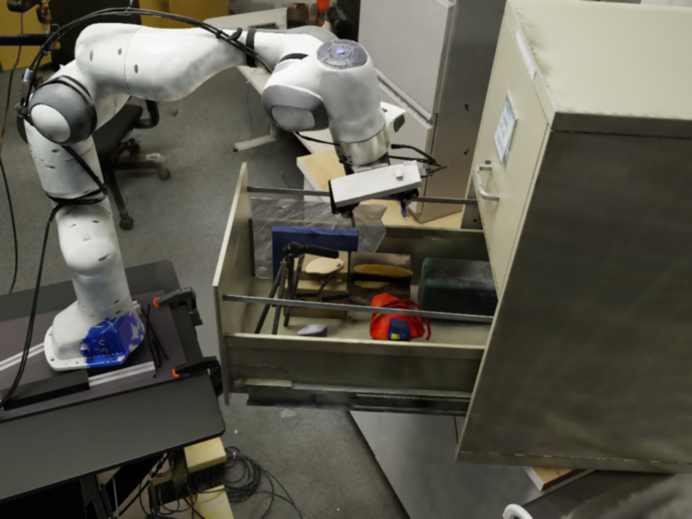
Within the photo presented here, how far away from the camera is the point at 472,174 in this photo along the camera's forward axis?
1.339m

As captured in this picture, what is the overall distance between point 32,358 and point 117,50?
867mm

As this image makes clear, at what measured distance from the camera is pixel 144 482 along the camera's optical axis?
2.121m

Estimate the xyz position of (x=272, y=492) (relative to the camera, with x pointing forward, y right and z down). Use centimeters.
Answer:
(224.2, -23.9, 76.0)

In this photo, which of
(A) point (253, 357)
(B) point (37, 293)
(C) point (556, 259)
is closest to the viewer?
(C) point (556, 259)

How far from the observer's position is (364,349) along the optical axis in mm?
1174

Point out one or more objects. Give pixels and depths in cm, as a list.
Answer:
- small black tripod [286, 264]: 125.0 cm
- office chair [102, 157]: 287.5 cm
- paper note [505, 136]: 106.0 cm

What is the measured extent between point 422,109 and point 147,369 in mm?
909

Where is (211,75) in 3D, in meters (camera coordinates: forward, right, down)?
(1.118, -0.218, -0.300)

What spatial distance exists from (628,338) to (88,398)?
1.137 m

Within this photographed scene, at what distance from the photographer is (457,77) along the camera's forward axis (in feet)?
5.390

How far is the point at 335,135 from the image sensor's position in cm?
103.8

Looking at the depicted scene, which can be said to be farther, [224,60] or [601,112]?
[224,60]

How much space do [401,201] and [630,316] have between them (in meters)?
0.411

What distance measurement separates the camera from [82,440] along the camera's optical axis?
147.5 cm

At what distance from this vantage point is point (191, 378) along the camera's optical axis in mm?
1618

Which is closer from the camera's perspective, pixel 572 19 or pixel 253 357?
pixel 572 19

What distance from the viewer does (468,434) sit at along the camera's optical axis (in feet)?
4.215
